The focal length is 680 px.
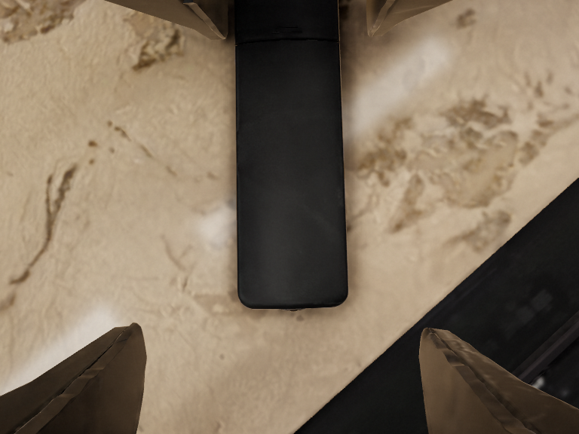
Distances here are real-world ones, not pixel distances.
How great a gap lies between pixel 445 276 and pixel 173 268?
0.321 feet

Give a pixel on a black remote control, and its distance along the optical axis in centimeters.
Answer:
(293,131), 23.6 centimeters

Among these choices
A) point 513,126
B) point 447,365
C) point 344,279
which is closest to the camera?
point 447,365

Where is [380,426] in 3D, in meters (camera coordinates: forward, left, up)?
(0.245, -0.033, -0.076)

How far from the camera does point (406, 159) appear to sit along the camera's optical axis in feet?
0.817

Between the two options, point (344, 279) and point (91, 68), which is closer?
point (344, 279)

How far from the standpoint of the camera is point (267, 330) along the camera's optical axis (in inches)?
9.42

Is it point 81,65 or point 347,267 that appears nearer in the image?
point 347,267

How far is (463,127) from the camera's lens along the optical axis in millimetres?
251

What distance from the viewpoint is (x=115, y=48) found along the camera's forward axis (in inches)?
10.15

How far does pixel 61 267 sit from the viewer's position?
24.4 cm

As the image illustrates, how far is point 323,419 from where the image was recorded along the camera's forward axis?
0.246 m

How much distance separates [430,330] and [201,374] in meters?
0.117

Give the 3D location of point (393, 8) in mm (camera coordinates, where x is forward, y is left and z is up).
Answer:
(203, -31, 63)

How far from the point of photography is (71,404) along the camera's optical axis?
100 mm

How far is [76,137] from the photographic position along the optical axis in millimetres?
252

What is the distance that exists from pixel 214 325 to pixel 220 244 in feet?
0.095

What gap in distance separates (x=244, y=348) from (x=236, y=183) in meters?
0.058
